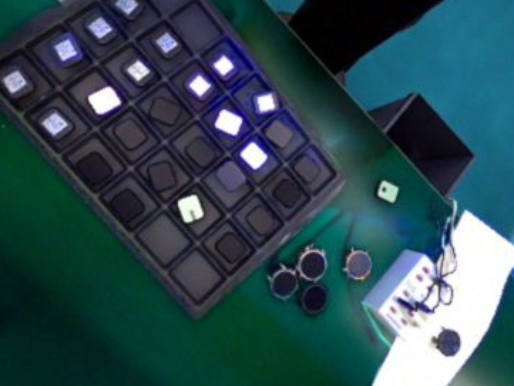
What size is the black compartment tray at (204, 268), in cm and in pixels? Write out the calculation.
True span ~ 49.5 cm
Edges: (59, 1), (277, 249)
Apparent span = sqrt((277 - 59)**2 + (249 - 1)**2) = 330 px
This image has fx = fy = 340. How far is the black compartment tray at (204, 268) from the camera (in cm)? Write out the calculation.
Depth = focal length * true span / apparent span = 340 * 49.5 / 330 = 51.0 cm
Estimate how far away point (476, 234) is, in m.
0.672
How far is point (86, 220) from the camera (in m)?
0.501
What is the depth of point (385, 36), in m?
0.544
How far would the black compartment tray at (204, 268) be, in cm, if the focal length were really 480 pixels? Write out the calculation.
Depth = focal length * true span / apparent span = 480 * 49.5 / 330 = 72.0 cm
